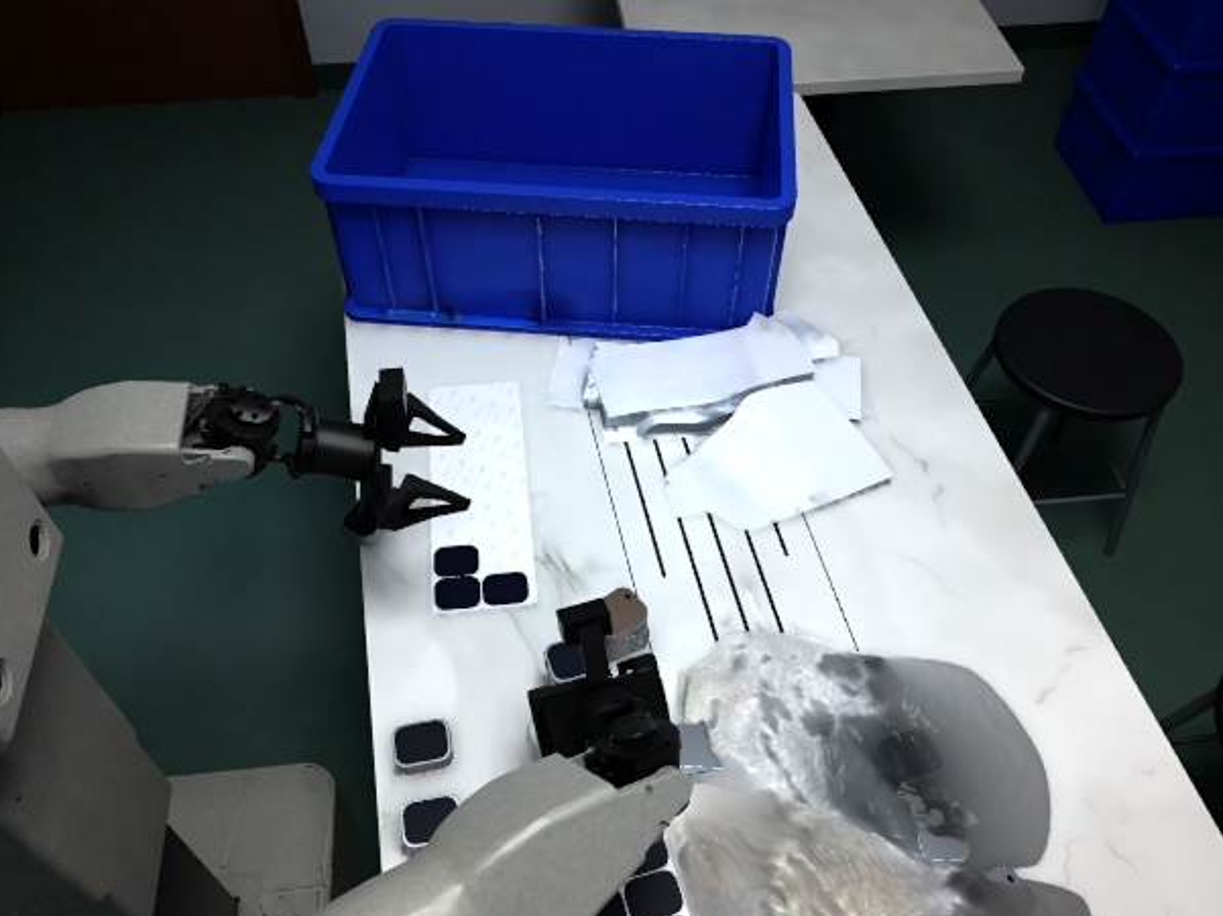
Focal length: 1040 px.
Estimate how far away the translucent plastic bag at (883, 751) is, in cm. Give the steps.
True span ≈ 37.2 cm
Opposite edges: (675, 712), (1047, 782)
Span in the image = sqrt((1047 - 675)^2 + (782 - 712)^2) = 379 px
Distance from the camera = focal length * true span / span in the image = 1040 * 37.2 / 379 = 102.1 cm
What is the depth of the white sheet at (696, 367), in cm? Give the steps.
True span ≈ 28.4 cm
Opposite edges: (598, 393), (799, 340)
Span in the image = sqrt((799 - 598)^2 + (393 - 340)^2) = 208 px
Distance from the camera = focal length * true span / span in the image = 1040 * 28.4 / 208 = 142.0 cm
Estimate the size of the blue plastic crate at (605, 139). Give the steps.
True span ≈ 59.8 cm
Opposite edges: (309, 169), (797, 192)
Span in the image = sqrt((797 - 309)^2 + (192 - 169)^2) = 489 px
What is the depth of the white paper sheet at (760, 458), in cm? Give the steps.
True span ≈ 24.2 cm
Opposite edges: (669, 493), (852, 424)
Span in the image = sqrt((852 - 669)^2 + (493 - 424)^2) = 196 px
Distance from the camera = focal length * true span / span in the image = 1040 * 24.2 / 196 = 128.4 cm
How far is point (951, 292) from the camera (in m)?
2.60
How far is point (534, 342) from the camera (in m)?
1.43
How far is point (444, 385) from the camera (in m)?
1.38
